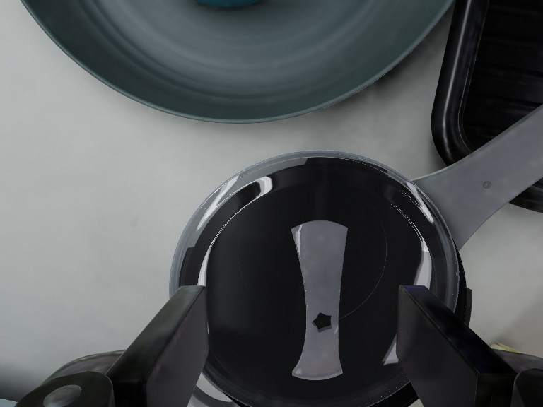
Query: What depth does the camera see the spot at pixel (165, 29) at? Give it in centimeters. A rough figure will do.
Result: Roughly 19 centimeters from the viewpoint.
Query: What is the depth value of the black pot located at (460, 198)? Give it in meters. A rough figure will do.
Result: Roughly 0.12 meters from the viewpoint.
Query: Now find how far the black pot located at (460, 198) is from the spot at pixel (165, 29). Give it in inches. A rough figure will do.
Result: I'd say 7 inches.
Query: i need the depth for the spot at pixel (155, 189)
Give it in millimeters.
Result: Roughly 207 millimeters.
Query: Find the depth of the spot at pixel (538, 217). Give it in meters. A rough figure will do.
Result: 0.19 meters from the camera.
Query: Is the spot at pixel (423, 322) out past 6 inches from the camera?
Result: nope
